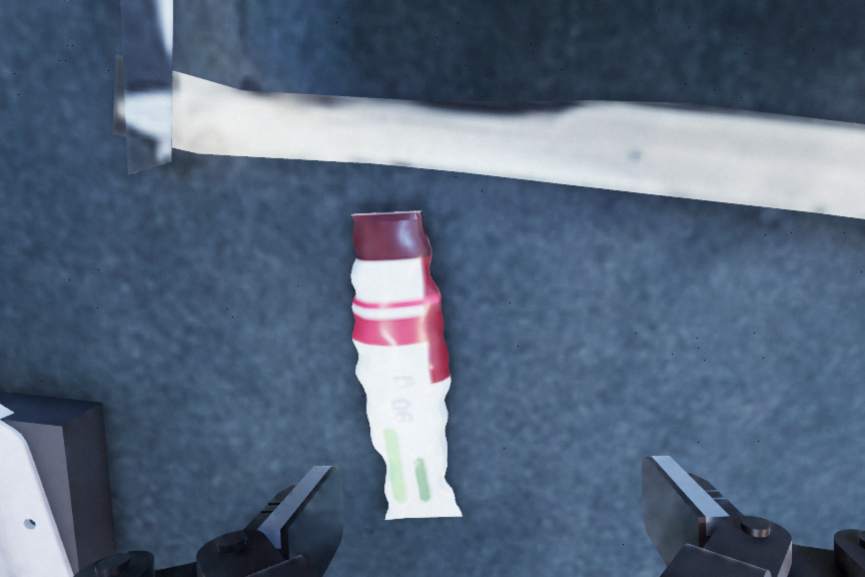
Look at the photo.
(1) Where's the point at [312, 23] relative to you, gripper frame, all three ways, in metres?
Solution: left by 0.074m / up by 0.167m / forward by 0.063m
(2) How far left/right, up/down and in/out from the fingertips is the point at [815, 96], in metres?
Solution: right by 0.136m / up by 0.137m / forward by 0.064m
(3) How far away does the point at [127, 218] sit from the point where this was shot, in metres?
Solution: 0.224m
